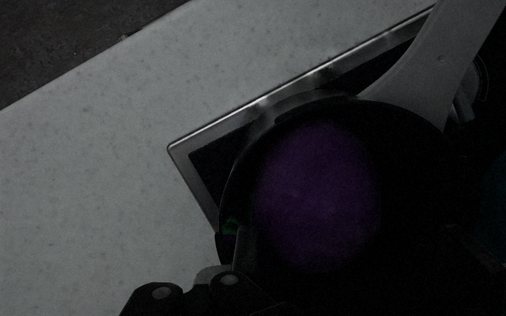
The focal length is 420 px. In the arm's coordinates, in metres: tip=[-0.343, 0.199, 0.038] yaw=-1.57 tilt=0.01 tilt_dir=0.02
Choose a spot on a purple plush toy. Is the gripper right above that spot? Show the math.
Purple plush toy: at (313, 229)
Going straight down, the gripper lands at: (329, 207)
Gap right in the image ~ -0.007 m
Gap up in the image ~ -0.012 m
Image right, in the arm's axes = (cos(yaw), sin(yaw)) = (cos(-1.57), sin(-1.57)) = (0.001, -1.000)
Image up, in the arm's axes = (-sin(yaw), cos(yaw)) = (1.000, 0.001)
Move = gap right * image right + gap up * image up = -0.007 * (0.001, -1.000) + (-0.012) * (1.000, 0.001) = (-0.012, 0.007) m
Goal = tip + move = (-0.343, 0.199) + (-0.012, 0.007) = (-0.355, 0.206) m
Distance to move = sqrt((-0.012)**2 + 0.007**2) = 0.014 m
Lined up (within 0.02 m)? 0.014 < 0.02, so yes
